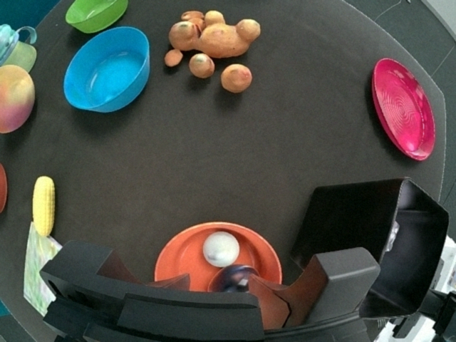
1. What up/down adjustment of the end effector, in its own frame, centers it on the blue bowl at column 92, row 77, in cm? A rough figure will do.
18 centimeters up.
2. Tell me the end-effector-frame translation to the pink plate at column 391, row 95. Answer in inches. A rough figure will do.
11 inches to the right; 7 inches up; 6 inches forward.
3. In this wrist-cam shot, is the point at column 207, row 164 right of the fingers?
No.
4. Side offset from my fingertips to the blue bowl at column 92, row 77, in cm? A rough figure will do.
18 centimeters to the left.
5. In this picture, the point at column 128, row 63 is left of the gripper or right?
Left.
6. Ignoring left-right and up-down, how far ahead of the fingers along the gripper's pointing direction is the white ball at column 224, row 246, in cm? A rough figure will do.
3 centimeters.
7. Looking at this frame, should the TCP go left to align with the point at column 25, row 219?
Yes.
